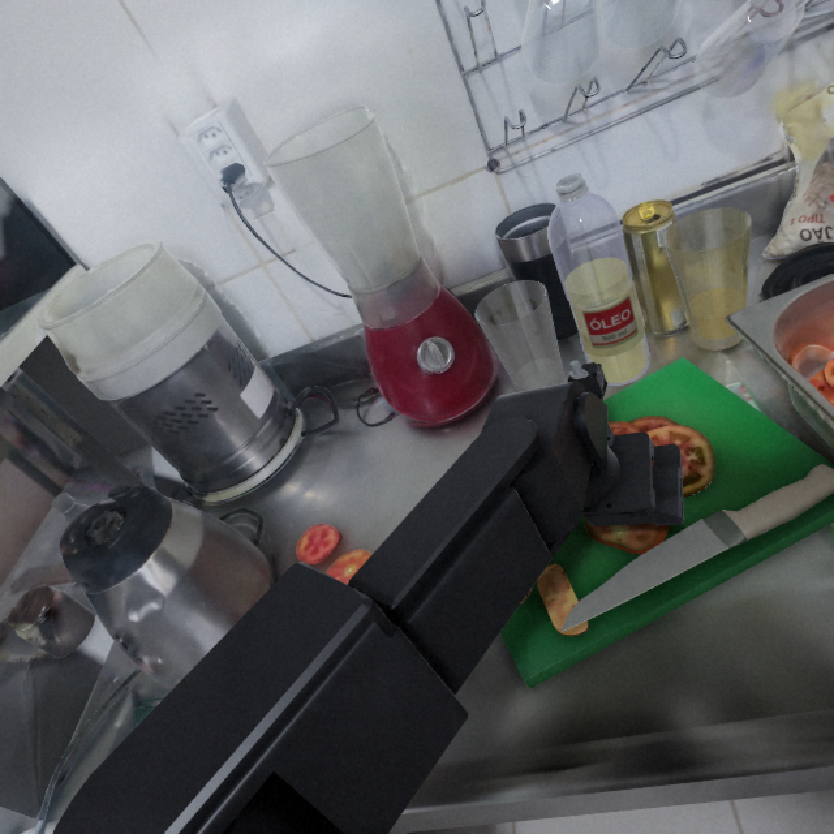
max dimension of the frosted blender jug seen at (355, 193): 26 centimetres.
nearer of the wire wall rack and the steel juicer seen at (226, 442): The wire wall rack.
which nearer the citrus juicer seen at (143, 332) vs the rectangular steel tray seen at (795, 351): The rectangular steel tray.
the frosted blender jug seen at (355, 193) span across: 11 centimetres.
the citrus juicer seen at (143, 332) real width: 19 centimetres.
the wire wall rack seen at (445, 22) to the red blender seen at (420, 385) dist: 42 centimetres.
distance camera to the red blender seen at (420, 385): 76 centimetres.
